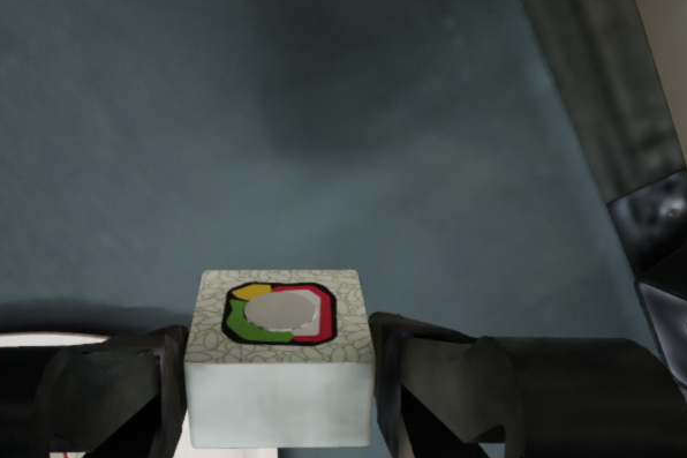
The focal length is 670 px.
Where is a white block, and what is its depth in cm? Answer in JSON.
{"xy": [317, 391], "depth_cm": 13.1}
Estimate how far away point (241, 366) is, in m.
0.128
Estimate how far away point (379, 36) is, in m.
0.191
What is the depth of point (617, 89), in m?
0.196
